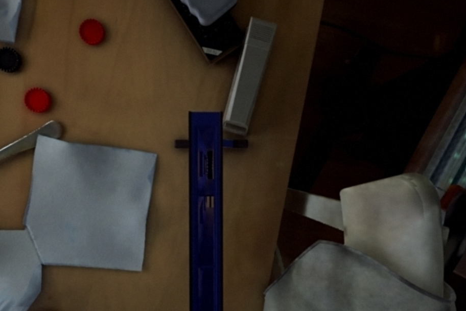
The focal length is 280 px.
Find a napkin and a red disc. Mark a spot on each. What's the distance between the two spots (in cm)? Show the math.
Napkin: at (68, 229), depth: about 37.5 cm
Red disc: at (94, 34), depth: about 36.8 cm
Gap in the image plane: about 26.3 cm
Depth gap = 37.5 - 36.8 = 0.7 cm
Distance = sqrt(gap in the image plane^2 + depth gap^2) = sqrt(26.3^2 + 0.7^2) = 26.3 cm
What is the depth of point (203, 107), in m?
0.379
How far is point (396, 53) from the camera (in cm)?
111.2
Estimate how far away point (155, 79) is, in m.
0.376
